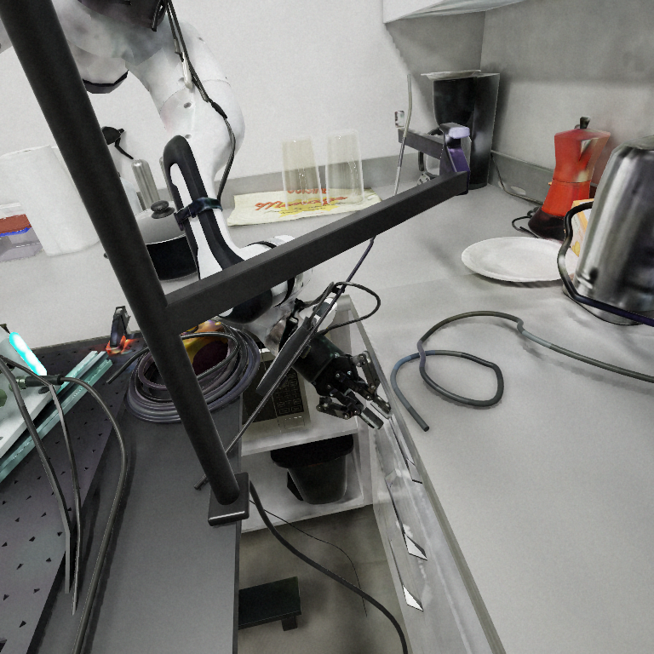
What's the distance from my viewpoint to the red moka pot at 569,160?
roughly 34.7 in
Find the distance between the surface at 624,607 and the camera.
roughly 13.1 in
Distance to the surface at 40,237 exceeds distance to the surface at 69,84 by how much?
roughly 38.4 in
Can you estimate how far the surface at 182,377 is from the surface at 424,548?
roughly 21.2 in
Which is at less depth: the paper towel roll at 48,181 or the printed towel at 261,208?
the paper towel roll
